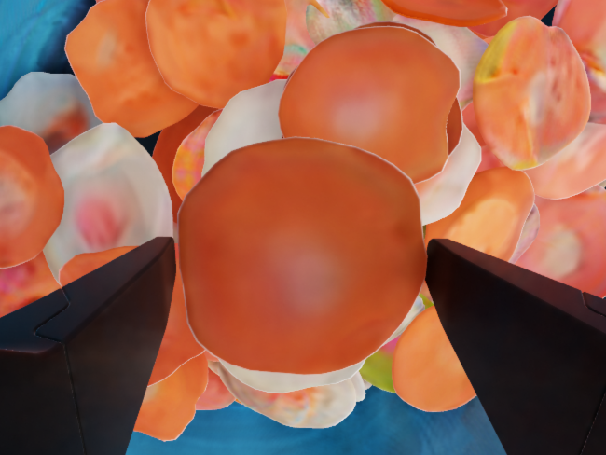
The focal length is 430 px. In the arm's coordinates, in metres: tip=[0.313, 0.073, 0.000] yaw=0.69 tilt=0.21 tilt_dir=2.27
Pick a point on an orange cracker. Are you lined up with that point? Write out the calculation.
Orange cracker: at (1, 176)
Where the gripper would land: (281, 209)
Error right in the picture ≈ -0.121 m
Error up in the picture ≈ 0.010 m
Picture right, in the arm's axes = (cos(yaw), sin(yaw)) = (cos(0.69), sin(0.69)) = (0.771, 0.637)
Picture up, in the arm's axes = (-sin(yaw), cos(yaw)) = (-0.637, 0.771)
Move = error right × picture right + error up × picture up = -0.121 × (0.771, 0.637) + 0.010 × (-0.637, 0.771) = (-0.100, -0.069) m
New position = tip + move = (0.313, 0.073) + (-0.100, -0.069) = (0.213, 0.004) m
Distance to move = √((-0.100)² + (-0.069)²) = 0.121 m
Lined up (within 0.02 m)? 0.121 ≥ 0.02, so no
